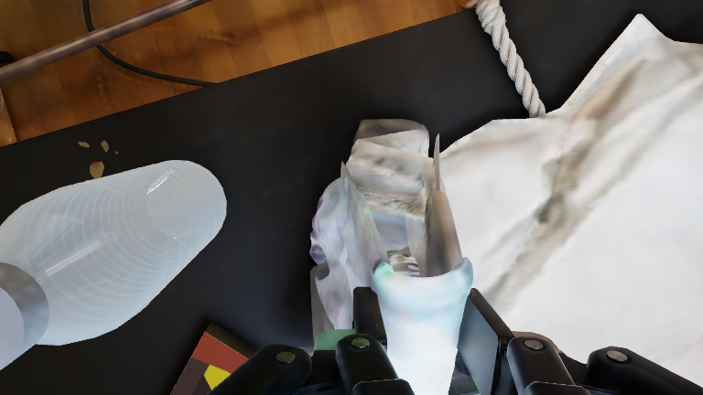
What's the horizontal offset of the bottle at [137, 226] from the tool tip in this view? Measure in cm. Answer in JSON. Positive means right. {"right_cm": -10.5}
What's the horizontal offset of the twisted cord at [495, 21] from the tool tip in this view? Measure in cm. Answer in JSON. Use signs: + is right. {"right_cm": 7.3}
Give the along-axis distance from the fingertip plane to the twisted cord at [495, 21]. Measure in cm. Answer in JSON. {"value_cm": 16.7}
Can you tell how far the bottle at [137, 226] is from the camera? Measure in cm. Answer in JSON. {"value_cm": 18.5}
